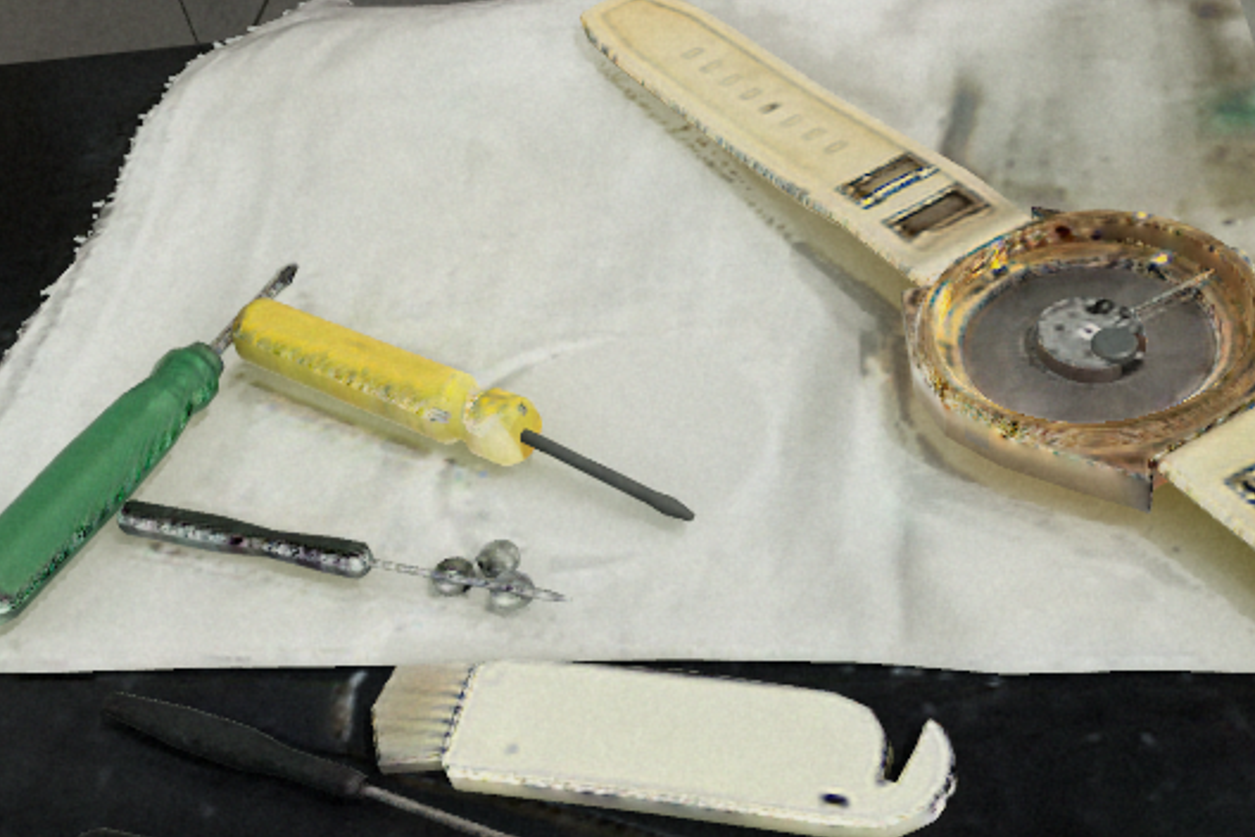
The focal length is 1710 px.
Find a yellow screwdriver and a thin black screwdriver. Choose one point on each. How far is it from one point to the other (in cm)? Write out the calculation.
Yellow screwdriver: pixel (455, 405), depth ≈ 27.9 cm
Thin black screwdriver: pixel (255, 745), depth ≈ 25.1 cm
Gap across the image ≈ 6.0 cm
Depth gap = 27.9 - 25.1 = 2.8 cm
Straight-line distance = √(gap across the image² + depth gap²) = √(6.0² + 2.8²) = 6.6 cm
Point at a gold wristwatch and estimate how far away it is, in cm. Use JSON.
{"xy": [1180, 414], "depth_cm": 24.2}
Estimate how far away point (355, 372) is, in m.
0.287
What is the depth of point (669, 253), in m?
0.309
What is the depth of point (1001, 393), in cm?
26.0
